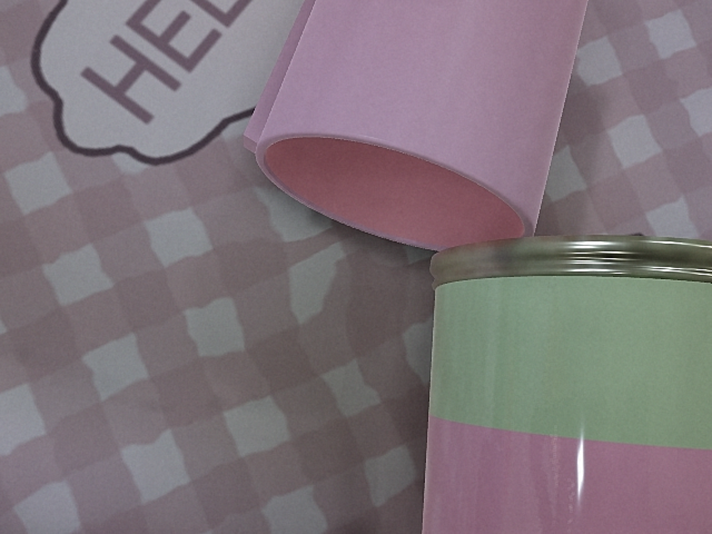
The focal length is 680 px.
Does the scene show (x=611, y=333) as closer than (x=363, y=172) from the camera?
Yes

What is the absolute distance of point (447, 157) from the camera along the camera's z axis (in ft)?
0.378

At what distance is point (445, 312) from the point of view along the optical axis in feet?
0.437

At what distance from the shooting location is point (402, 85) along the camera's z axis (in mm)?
117

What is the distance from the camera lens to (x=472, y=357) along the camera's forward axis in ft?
0.403

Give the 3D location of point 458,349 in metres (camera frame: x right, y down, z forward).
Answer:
(0.019, 0.015, 0.126)

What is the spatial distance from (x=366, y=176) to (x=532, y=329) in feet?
0.236

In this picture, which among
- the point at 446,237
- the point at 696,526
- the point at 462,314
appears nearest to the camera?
the point at 696,526

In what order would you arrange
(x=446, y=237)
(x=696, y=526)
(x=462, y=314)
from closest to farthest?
(x=696, y=526), (x=462, y=314), (x=446, y=237)

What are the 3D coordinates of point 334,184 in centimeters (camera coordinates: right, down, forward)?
(-0.5, -2.0, 16.8)

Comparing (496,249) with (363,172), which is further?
(363,172)

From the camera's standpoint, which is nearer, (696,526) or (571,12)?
(696,526)

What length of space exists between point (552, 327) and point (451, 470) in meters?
0.033

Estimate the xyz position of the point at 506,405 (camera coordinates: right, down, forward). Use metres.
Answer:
(0.025, 0.023, 0.115)

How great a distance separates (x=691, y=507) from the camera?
0.104m

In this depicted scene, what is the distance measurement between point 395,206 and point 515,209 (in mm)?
51

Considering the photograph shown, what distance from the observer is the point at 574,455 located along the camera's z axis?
10.8cm

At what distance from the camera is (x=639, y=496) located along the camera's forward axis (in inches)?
4.11

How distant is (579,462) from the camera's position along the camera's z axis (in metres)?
0.107

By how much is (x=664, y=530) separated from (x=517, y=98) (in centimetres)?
7.5

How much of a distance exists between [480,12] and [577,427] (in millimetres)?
73

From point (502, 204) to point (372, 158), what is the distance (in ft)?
0.118

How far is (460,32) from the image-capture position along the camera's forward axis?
0.393ft
